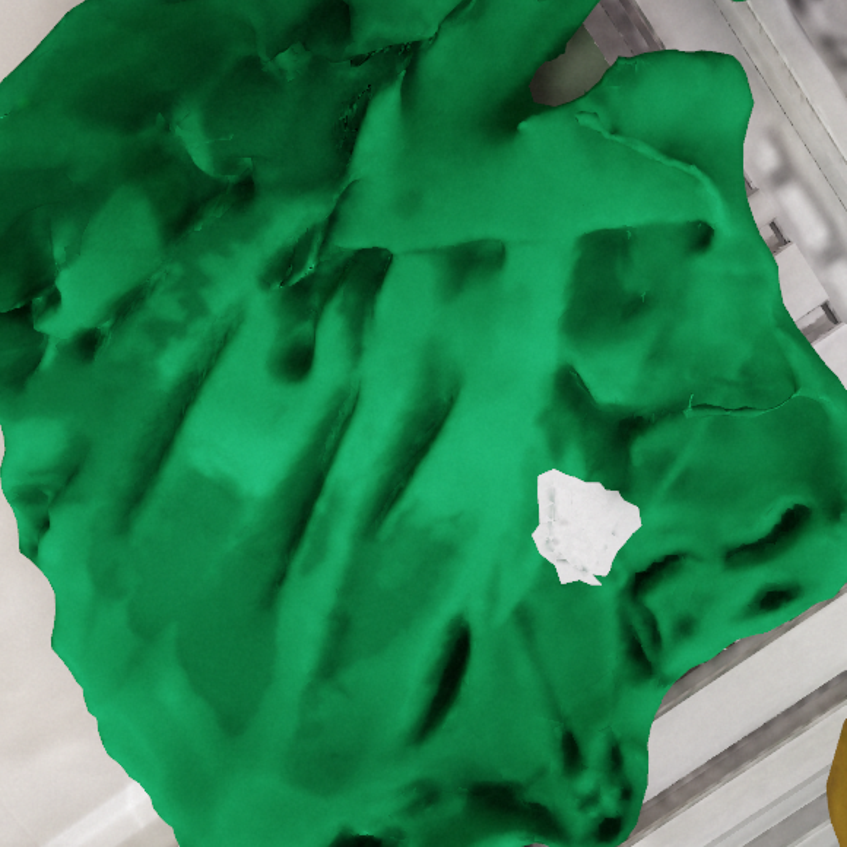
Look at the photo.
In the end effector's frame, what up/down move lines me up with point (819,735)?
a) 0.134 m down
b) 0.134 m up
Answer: a
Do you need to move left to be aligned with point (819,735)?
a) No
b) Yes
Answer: a
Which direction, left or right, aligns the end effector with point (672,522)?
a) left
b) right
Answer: b
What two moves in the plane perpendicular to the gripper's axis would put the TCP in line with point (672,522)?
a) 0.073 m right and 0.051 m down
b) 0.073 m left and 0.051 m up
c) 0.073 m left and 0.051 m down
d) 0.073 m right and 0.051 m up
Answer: a
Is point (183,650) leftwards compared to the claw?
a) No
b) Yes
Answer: b
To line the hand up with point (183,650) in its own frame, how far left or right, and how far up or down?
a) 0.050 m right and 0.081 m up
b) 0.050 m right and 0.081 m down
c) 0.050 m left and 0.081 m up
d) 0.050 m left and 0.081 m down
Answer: d
